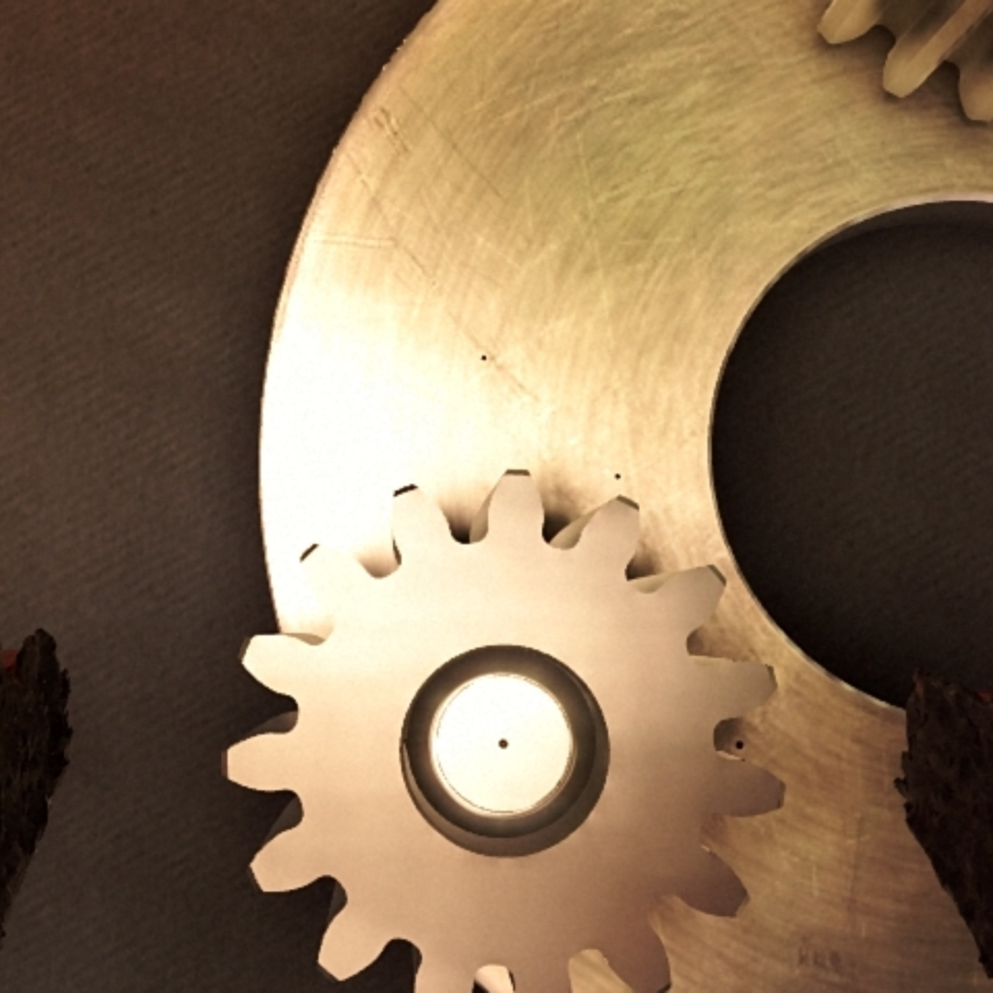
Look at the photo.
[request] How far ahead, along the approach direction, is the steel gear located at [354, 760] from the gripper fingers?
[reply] 0.5 centimetres
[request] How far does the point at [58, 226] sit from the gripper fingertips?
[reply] 7.6 centimetres
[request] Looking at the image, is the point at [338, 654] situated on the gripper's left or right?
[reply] Left
